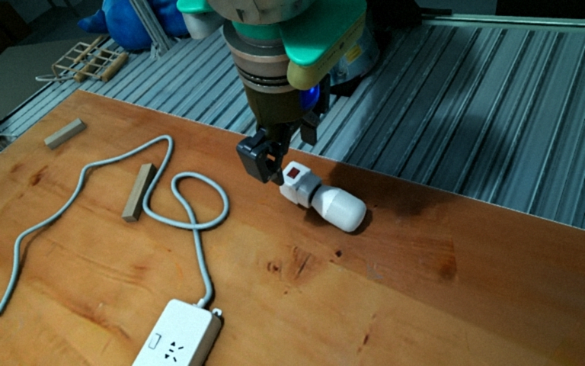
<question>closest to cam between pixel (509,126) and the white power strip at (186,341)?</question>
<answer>The white power strip at (186,341).</answer>
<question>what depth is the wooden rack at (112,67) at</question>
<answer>103.1 cm.</answer>
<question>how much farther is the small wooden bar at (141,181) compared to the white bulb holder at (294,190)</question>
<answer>17.1 cm.</answer>
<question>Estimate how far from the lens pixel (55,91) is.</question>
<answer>108.1 cm.</answer>
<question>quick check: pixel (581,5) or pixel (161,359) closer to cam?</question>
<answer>Pixel (161,359).</answer>
